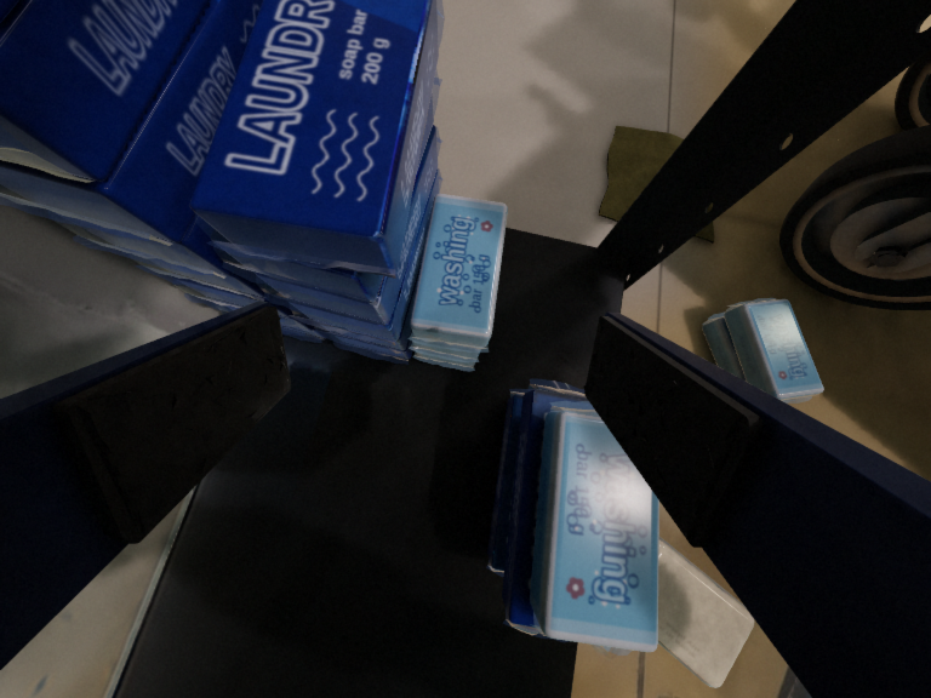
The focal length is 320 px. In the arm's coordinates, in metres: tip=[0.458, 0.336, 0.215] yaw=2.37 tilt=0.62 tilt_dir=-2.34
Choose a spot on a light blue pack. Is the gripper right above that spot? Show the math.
Light blue pack: at (451, 251)
Going straight down, the gripper lands at: (448, 401)
Error right in the picture ≈ 0.000 m
Error up in the picture ≈ 0.087 m
Picture right, in the arm's axes = (cos(yaw), sin(yaw)) = (cos(2.37), sin(2.37)) = (-0.717, 0.697)
Picture up, in the arm's axes = (-sin(yaw), cos(yaw)) = (-0.697, -0.717)
Move = error right × picture right + error up × picture up = 0.000 × (-0.717, 0.697) + 0.087 × (-0.697, -0.717) = (-0.061, -0.062) m
Target = tip + move = (0.458, 0.336) + (-0.061, -0.062) = (0.397, 0.274) m
Length of the move = √((-0.061)² + (-0.062)²) = 0.087 m
Lined up (within 0.02 m)? 0.087 ≥ 0.02, so no
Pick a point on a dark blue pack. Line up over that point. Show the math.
Dark blue pack: at (321, 66)
Going straight down, the gripper lands at: (448, 401)
Error right in the picture ≈ -0.045 m
Error up in the picture ≈ 0.101 m
Picture right, in the arm's axes = (cos(yaw), sin(yaw)) = (cos(2.37), sin(2.37)) = (-0.717, 0.697)
Picture up, in the arm's axes = (-sin(yaw), cos(yaw)) = (-0.697, -0.717)
Move = error right × picture right + error up × picture up = -0.045 × (-0.717, 0.697) + 0.101 × (-0.697, -0.717) = (-0.038, -0.104) m
Target = tip + move = (0.458, 0.336) + (-0.038, -0.104) = (0.420, 0.232) m
Length of the move = √((-0.038)² + (-0.104)²) = 0.111 m
Lined up before the move (within 0.02 m)? 0.111 ≥ 0.02, so no
